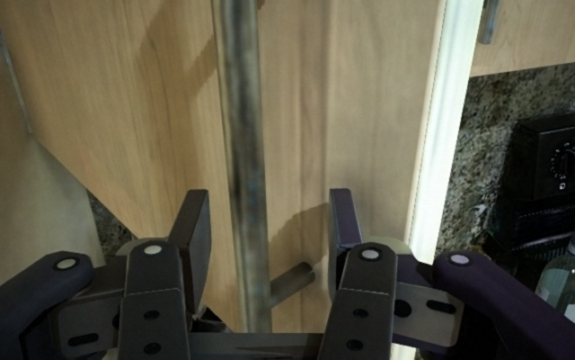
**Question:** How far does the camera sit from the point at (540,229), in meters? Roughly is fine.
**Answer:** 1.14 m, roughly.

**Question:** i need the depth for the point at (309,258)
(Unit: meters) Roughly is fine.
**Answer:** 0.21 m or so.

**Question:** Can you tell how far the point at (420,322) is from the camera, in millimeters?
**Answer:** About 120 mm.

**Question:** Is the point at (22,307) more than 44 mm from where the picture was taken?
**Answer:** Yes

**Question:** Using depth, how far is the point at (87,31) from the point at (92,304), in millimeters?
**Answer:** Close to 213 mm.

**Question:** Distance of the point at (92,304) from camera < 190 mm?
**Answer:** Yes

